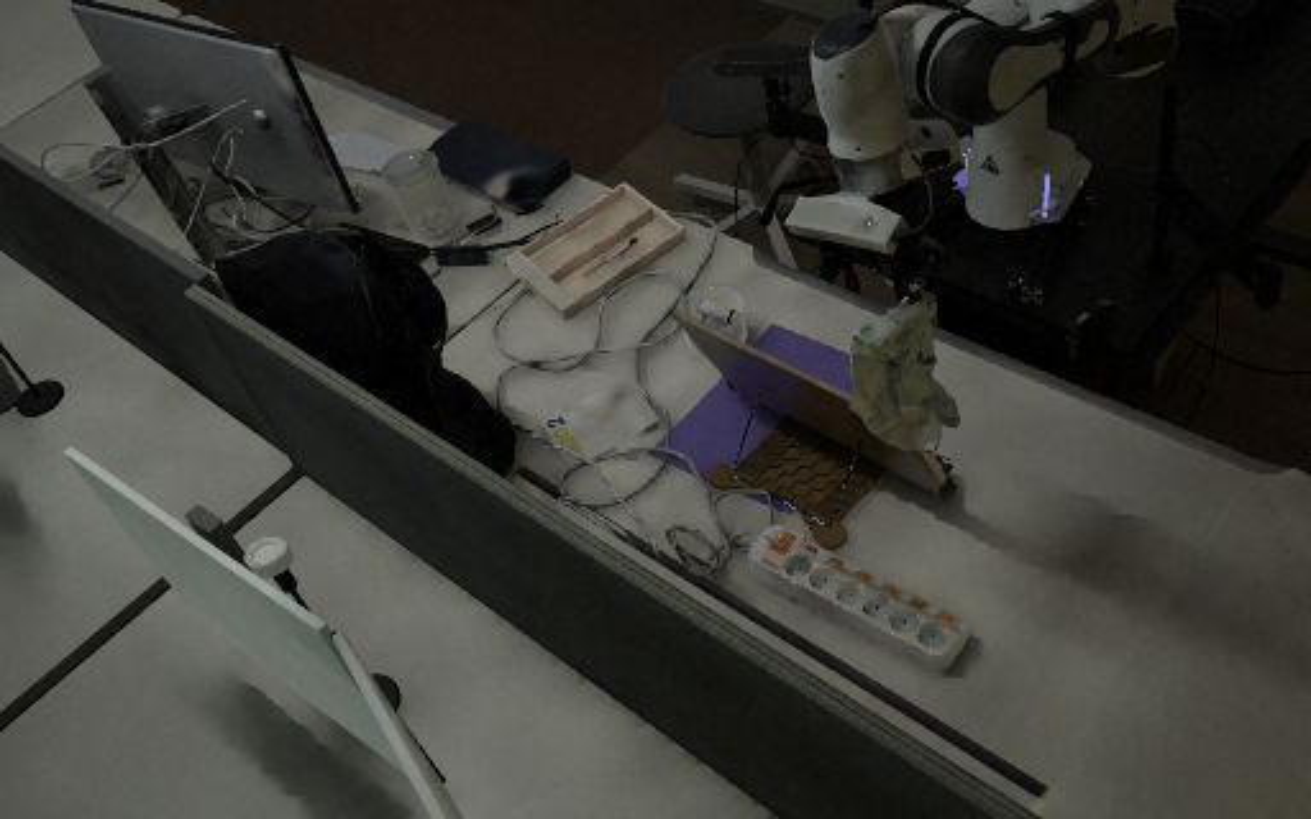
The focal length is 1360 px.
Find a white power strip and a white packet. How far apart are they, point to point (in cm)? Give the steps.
White power strip: pixel (925, 628), depth ≈ 176.3 cm
White packet: pixel (600, 413), depth ≈ 219.6 cm
Gap in the image plane ≈ 52.1 cm
Depth gap = 219.6 - 176.3 = 43.3 cm
Total distance = √(gap in the image plane² + depth gap²) = √(52.1² + 43.3²) = 67.7 cm
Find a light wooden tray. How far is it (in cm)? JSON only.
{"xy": [549, 267], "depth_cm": 245.7}
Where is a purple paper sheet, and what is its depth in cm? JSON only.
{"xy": [718, 426], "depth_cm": 212.4}
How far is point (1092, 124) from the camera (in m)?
2.389
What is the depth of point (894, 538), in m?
1.907
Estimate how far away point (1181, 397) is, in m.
2.892
